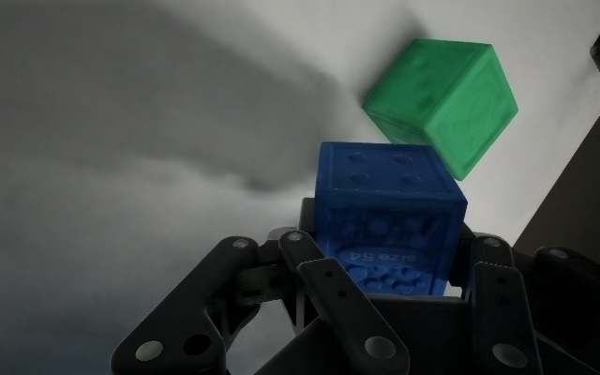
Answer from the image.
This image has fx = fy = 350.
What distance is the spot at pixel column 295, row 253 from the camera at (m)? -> Roughly 0.111 metres from the viewpoint.
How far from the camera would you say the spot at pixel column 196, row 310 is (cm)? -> I'd say 8.7 centimetres.
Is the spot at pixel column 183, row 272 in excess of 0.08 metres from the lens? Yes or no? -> yes
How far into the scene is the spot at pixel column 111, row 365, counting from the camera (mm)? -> The depth is 73 millimetres.
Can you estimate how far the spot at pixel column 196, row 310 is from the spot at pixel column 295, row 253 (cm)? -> That's roughly 3.6 centimetres.
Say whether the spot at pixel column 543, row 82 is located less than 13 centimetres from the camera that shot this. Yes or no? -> no
